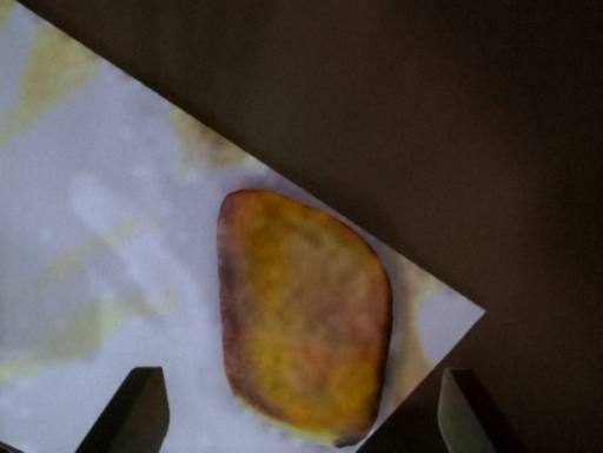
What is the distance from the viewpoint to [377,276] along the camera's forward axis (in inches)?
4.38

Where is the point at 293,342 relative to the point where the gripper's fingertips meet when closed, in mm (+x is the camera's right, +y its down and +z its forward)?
(-3, -3, 12)

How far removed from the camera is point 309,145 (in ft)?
0.35

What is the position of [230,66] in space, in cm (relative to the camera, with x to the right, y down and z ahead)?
(-2.2, -4.8, 9.9)

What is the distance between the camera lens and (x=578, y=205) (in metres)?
0.11

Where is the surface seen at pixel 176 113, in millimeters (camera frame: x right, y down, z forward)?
(-39, -35, 101)

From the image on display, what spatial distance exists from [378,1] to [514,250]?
3.66 inches

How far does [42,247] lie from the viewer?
0.372 ft

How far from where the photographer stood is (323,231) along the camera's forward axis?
0.349ft

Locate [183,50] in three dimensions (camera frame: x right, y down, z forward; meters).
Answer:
(-0.035, -0.053, 0.098)

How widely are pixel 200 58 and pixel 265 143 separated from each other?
3.1 cm

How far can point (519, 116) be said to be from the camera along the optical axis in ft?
0.34

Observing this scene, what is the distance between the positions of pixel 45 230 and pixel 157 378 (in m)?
0.07

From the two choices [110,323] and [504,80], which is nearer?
[504,80]

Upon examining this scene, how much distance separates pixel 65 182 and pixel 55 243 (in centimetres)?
2.2

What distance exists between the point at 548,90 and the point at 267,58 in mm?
86

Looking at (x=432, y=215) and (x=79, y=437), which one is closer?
(x=432, y=215)

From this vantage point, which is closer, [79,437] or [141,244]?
[141,244]

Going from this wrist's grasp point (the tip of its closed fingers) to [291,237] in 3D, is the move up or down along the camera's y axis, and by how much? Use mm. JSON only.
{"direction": "up", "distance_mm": 41}

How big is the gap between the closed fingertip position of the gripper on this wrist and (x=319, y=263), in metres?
0.03

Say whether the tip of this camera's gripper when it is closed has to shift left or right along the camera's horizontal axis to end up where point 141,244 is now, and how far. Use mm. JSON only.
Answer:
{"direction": "left", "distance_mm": 56}

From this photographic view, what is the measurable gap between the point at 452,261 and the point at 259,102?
0.09m

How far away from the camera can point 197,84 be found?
101 mm

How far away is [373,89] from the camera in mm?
101

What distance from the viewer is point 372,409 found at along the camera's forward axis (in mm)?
128
